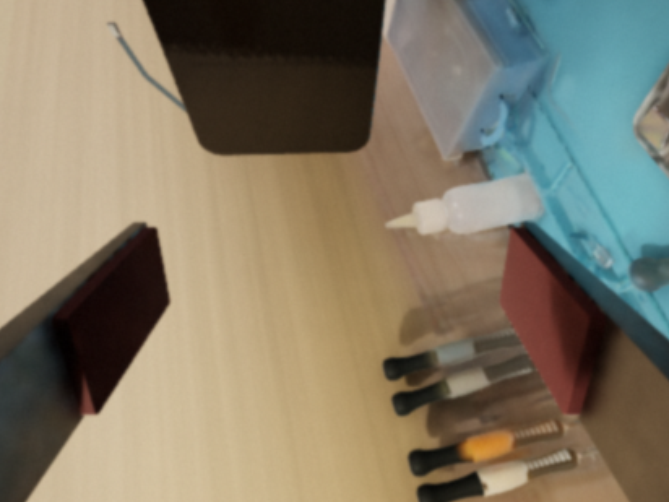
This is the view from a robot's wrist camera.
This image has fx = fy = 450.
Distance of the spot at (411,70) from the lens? about 42.2 centimeters
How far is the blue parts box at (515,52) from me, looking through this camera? about 29.3 centimeters
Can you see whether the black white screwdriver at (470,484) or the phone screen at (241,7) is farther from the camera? the black white screwdriver
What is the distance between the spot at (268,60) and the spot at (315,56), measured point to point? about 1.7 centimeters
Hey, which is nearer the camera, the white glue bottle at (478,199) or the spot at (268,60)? the spot at (268,60)
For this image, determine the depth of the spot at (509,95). about 31.9 centimeters
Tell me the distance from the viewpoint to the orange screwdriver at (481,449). about 29.5 centimeters
